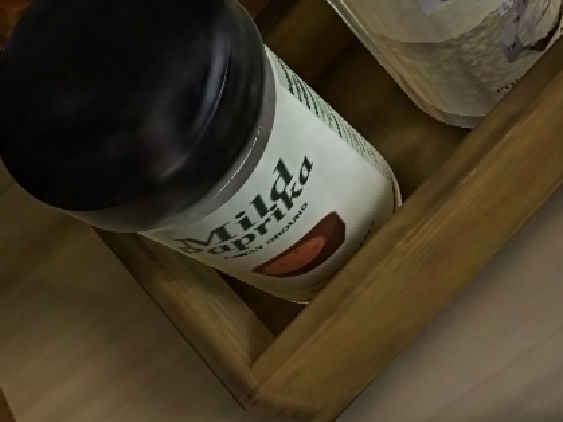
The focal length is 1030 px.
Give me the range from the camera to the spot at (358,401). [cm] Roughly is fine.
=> 27
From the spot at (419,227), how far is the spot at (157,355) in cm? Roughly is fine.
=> 11
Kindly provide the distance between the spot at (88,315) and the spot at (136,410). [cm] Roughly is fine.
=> 3
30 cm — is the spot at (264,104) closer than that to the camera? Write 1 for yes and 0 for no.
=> 1
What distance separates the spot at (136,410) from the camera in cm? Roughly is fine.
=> 29
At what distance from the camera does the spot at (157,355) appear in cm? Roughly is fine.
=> 30
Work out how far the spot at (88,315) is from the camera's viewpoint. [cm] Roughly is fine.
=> 31
